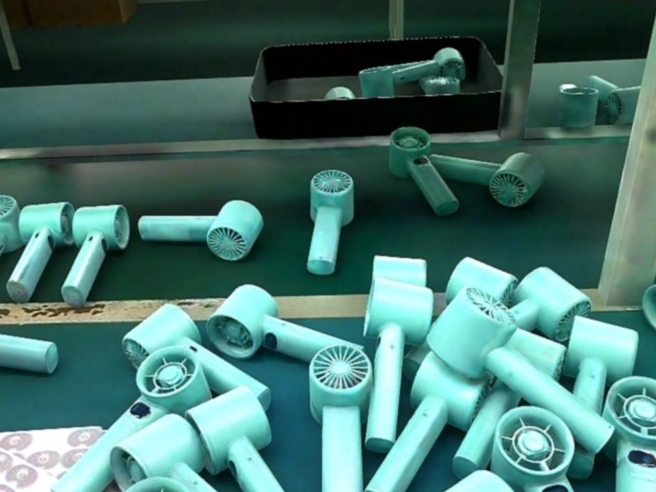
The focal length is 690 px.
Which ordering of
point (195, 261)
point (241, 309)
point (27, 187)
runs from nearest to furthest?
point (241, 309)
point (195, 261)
point (27, 187)

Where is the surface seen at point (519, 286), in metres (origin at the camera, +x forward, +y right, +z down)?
(0.671, 0.184, 0.039)

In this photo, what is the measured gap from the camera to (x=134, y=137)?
111.0cm

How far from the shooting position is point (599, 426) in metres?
0.513

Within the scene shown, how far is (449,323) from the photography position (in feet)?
1.799

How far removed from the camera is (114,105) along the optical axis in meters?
1.231

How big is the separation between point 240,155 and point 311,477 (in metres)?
0.596

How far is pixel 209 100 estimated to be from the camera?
4.040 feet

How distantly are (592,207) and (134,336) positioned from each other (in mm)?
581

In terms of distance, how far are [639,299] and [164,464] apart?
0.488 m

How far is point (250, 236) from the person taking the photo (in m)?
0.787

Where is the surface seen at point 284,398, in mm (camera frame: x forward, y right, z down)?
(625, -39, 137)

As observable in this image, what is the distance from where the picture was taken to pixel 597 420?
0.519 m

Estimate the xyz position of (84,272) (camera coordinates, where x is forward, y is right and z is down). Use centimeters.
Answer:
(74.3, -26.6, 2.8)

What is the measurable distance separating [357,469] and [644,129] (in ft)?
1.237

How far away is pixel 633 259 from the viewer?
2.222 feet

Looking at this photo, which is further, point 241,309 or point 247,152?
point 247,152

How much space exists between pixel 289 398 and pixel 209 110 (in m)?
0.703

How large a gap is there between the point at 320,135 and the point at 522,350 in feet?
1.873

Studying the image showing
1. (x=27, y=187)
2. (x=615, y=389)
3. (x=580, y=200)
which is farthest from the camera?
(x=27, y=187)

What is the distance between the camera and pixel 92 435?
591mm

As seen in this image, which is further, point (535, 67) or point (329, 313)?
point (535, 67)

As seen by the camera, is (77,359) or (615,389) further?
(77,359)
